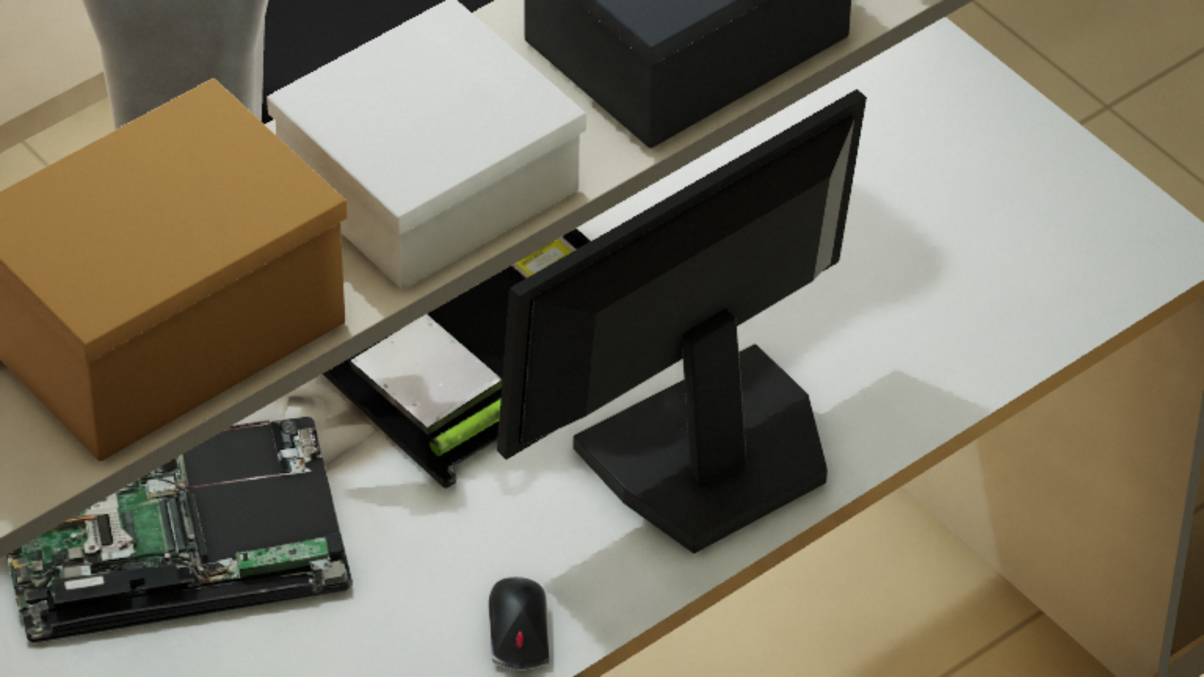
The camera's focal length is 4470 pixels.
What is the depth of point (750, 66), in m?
4.041
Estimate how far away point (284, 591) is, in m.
4.503
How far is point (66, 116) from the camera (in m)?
6.092
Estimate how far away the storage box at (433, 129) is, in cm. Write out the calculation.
Real size ~ 21.1 cm
Edges: (380, 36), (495, 237)
Size in pixels = sqrt((495 - 380)**2 + (237 - 36)**2) = 232 px
Depth = focal length * real size / size in pixels = 4470 * 21.1 / 232 = 406.5 cm
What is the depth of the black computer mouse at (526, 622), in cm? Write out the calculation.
Real size ~ 5.8 cm
Edges: (489, 624), (547, 621)
Size in pixels = sqrt((547 - 489)**2 + (624 - 621)**2) = 58 px
Depth = focal length * real size / size in pixels = 4470 * 5.8 / 58 = 447.0 cm
